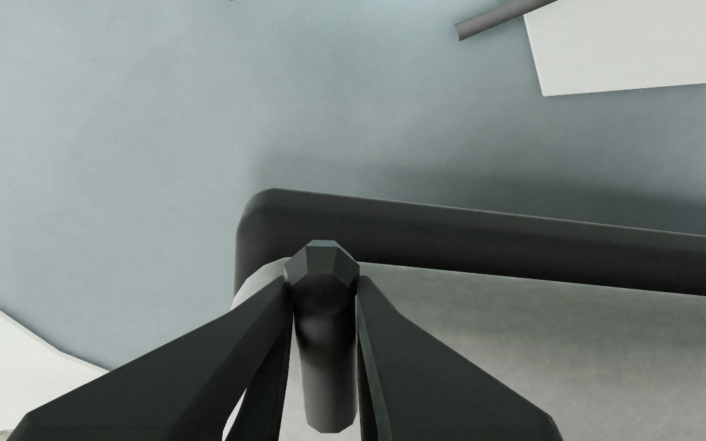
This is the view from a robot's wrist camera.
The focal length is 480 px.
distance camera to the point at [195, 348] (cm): 7.5
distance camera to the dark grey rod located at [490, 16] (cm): 33.5
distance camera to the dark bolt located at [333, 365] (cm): 12.2
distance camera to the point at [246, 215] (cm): 30.5
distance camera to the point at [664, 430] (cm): 25.8
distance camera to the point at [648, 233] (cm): 34.8
